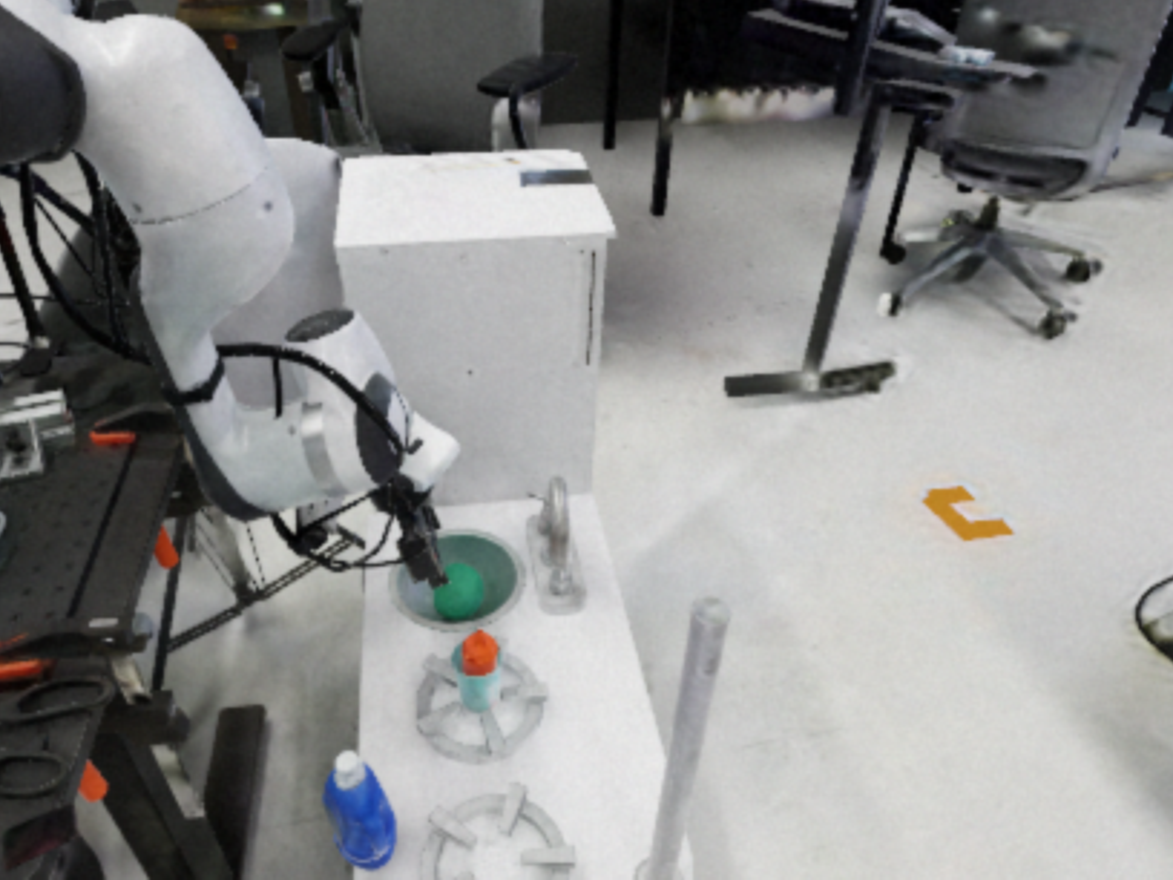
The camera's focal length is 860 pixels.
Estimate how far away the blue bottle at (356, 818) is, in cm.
75.1
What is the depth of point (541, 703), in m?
0.884
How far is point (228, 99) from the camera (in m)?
0.570
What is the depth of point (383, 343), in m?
0.979
